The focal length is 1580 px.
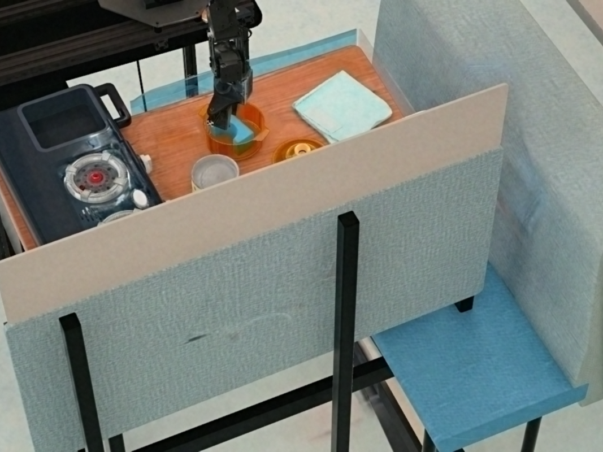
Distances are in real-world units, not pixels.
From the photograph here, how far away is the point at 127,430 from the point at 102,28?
62.3 centimetres

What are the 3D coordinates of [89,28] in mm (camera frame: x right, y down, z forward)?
(-326, -303, 2429)

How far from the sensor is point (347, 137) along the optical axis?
2298 mm

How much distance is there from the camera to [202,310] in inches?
78.91

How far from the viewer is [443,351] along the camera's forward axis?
2.314 meters

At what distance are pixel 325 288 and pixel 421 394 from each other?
275 millimetres

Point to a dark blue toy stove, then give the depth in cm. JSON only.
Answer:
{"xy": [44, 167], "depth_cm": 221.4}

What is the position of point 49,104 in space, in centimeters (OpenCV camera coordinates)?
(-36.8, -17.7, 230.6)

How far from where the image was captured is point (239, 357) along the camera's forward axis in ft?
6.964

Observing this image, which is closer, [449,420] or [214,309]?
[214,309]

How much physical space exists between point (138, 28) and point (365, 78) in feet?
1.145

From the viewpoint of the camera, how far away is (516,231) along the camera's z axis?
230.1cm

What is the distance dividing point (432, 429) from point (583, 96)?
0.511m

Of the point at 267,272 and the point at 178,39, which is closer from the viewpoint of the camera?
the point at 267,272

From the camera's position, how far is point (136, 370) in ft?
6.682

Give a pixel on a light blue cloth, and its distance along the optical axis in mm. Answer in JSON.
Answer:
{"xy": [338, 98], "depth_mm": 2346}

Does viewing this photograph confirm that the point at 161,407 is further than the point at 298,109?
No

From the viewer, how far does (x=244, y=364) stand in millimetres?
2141

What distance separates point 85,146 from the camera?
2.239 meters
